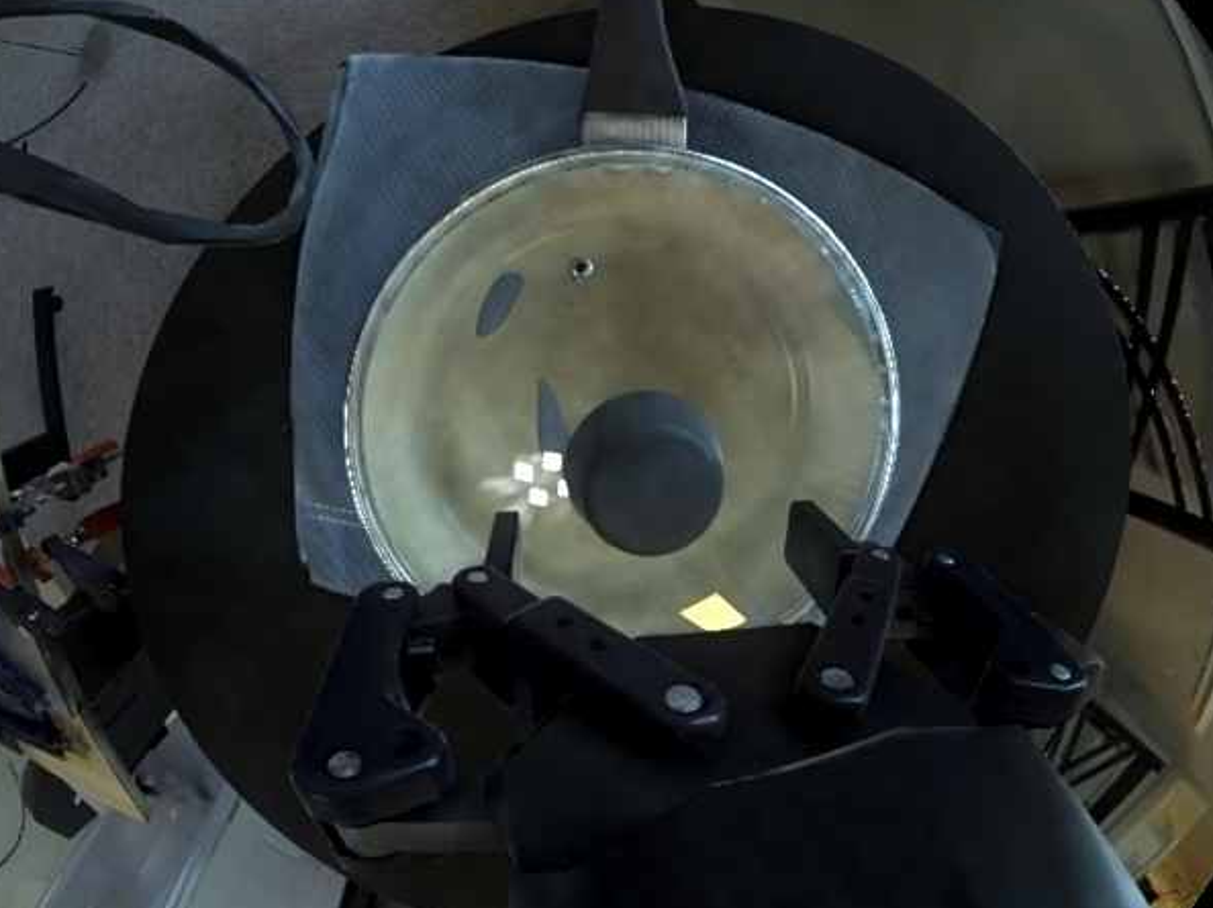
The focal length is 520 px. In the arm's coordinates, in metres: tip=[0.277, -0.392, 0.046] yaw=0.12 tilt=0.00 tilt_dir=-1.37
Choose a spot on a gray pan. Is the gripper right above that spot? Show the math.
Gray pan: pixel (650, 90)
Going straight down, the gripper lands at: (647, 504)
Error right in the image ≈ 0.012 m
Error up in the image ≈ 0.166 m
Image right, in the arm's axes = (cos(yaw), sin(yaw)) = (cos(0.12), sin(0.12)) = (0.993, 0.120)
Image up, in the arm's axes = (-sin(yaw), cos(yaw)) = (-0.120, 0.993)
Move = error right × image right + error up × image up = 0.012 × (0.993, 0.120) + 0.166 × (-0.120, 0.993) = (-0.008, 0.166) m
Target = tip + move = (0.277, -0.392) + (-0.008, 0.166) = (0.269, -0.226) m
Length of the move = √((-0.008)² + 0.166²) = 0.166 m
Lined up (within 0.02 m)? 0.166 ≥ 0.02, so no
